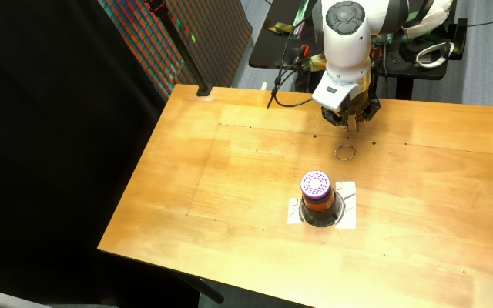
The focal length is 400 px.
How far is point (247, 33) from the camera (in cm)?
242.9
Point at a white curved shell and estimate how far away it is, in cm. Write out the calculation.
Location: (434, 14)
Edge pixels: (420, 8), (437, 27)
Size in pixels = sqrt((437 - 420)^2 + (27 - 8)^2) = 25 px
Real size: about 7.2 cm
Distance from the camera = focal length * real size / size in pixels = 400 * 7.2 / 25 = 115.2 cm
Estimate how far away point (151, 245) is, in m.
1.07
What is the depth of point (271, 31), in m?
1.42
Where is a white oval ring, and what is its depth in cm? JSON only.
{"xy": [449, 46], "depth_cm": 113.7}
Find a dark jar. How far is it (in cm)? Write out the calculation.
Location: (310, 204)
Edge pixels: (305, 203), (334, 195)
Size in pixels = sqrt((334 - 305)^2 + (203 - 195)^2) = 30 px
Real size: about 6.9 cm
Distance from the camera = focal length * real size / size in pixels = 400 * 6.9 / 30 = 92.0 cm
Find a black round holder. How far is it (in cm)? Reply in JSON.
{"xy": [340, 218], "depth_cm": 97.4}
